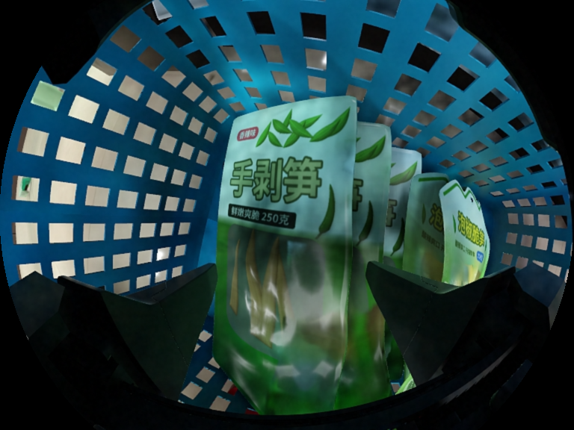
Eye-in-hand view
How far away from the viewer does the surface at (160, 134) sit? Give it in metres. Somewhere near 0.109m.
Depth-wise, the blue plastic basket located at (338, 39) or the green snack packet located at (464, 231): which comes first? The closer one is the blue plastic basket.
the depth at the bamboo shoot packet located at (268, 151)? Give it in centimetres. It's 13.6cm away.
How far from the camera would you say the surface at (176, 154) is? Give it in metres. It's roughly 0.130m from the lens.
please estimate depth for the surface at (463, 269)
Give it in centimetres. 10.8cm or so.
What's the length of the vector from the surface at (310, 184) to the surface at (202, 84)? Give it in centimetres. Around 11.0cm.
